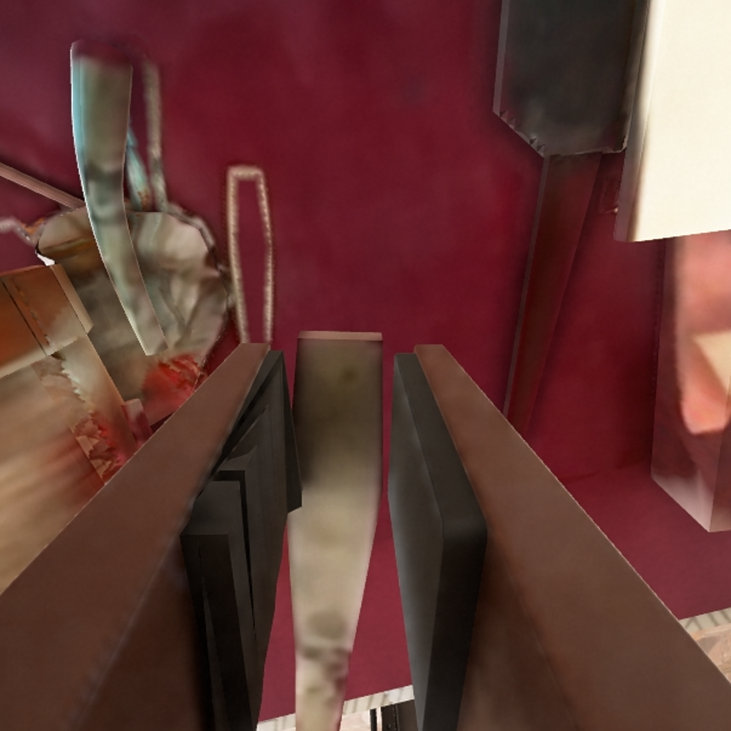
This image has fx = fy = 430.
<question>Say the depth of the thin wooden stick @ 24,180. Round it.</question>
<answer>approx. 0.16 m</answer>
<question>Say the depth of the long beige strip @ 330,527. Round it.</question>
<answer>approx. 0.08 m</answer>
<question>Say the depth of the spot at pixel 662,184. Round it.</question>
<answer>approx. 0.12 m</answer>
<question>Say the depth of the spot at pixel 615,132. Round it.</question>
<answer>approx. 0.15 m</answer>
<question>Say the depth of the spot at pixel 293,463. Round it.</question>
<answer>approx. 0.07 m</answer>
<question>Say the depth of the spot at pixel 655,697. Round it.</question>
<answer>approx. 0.02 m</answer>
